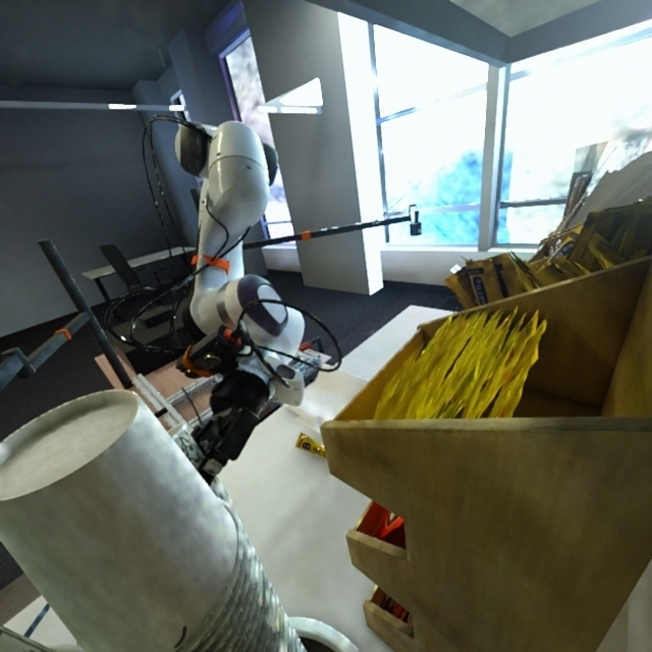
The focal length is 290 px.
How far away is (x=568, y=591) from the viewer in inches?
5.02

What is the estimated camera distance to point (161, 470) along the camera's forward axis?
133 mm

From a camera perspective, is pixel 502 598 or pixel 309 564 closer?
pixel 502 598

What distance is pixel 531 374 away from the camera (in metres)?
0.252

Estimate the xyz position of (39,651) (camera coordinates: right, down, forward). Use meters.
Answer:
(-0.112, 0.127, 0.114)

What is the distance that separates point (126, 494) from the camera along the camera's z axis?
11.8cm

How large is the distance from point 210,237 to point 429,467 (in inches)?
20.98

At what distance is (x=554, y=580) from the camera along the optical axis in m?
0.130

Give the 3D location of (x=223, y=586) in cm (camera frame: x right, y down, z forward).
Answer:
(-5.6, 14.1, 15.9)

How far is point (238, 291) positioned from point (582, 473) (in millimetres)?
425

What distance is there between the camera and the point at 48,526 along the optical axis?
4.09 inches

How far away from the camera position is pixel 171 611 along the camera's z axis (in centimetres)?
13.6

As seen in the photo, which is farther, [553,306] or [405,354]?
[405,354]

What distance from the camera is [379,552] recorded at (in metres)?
0.230

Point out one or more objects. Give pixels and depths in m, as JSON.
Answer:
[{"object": "yellow packets", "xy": [422, 388], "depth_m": 0.179}]

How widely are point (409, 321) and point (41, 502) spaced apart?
962mm

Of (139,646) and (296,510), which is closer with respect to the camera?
(139,646)

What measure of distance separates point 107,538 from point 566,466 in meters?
0.174
